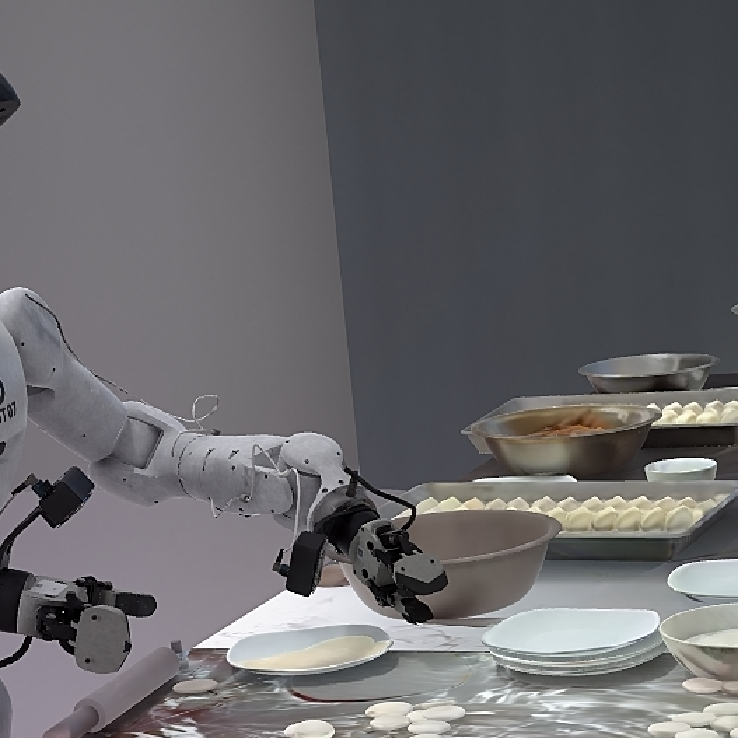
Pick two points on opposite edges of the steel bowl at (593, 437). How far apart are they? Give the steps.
True span ≈ 24.5 cm
Edge pixels: (487, 446), (646, 438)
Apparent span = √((646 − 487)² + (446 − 438)²) = 159 px
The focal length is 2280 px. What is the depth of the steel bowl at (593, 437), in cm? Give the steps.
Depth = focal length × true span / apparent span = 2280 × 24.5 / 159 = 351.3 cm
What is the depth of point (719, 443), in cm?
365.2
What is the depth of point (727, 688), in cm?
229.9
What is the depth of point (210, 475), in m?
2.743
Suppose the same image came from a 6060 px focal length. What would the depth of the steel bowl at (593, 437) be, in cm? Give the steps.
Depth = focal length × true span / apparent span = 6060 × 24.5 / 159 = 933.8 cm
